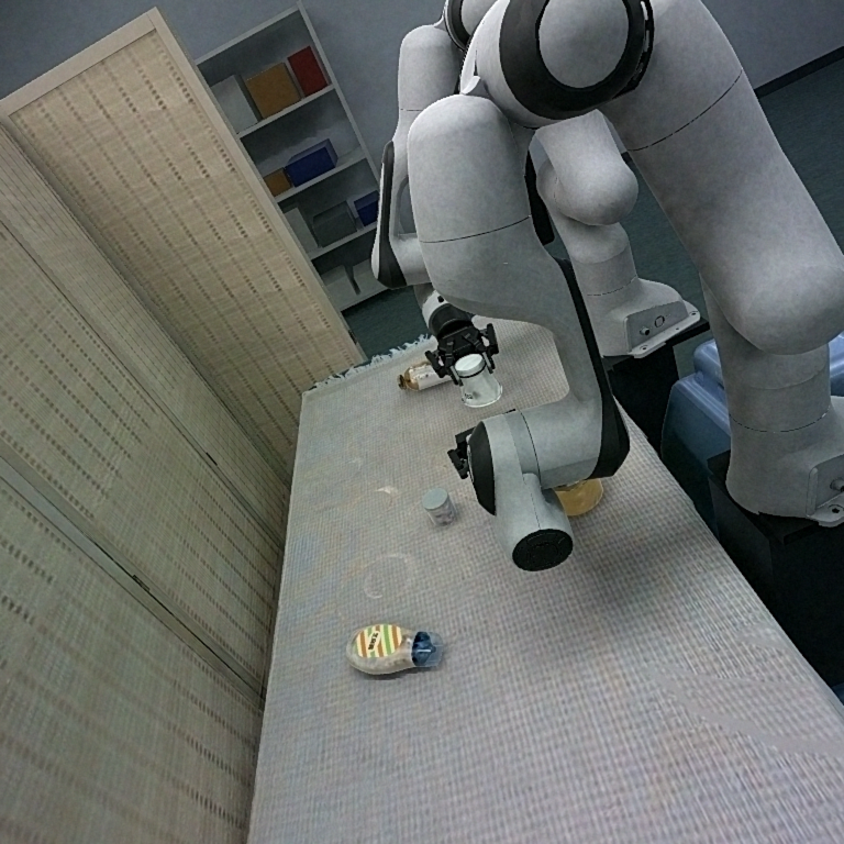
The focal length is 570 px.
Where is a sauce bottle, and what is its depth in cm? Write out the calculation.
Location: (362, 650)
Endpoints: (384, 623), (384, 673)
Span in the image = 673 - 623 = 50 px
Real span ≈ 7.0 cm
Depth = focal length · real span / span in the image = 570 · 7.0 / 50 = 79.8 cm
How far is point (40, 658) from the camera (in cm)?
65.3
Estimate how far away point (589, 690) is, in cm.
69.0
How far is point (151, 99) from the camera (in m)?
1.336
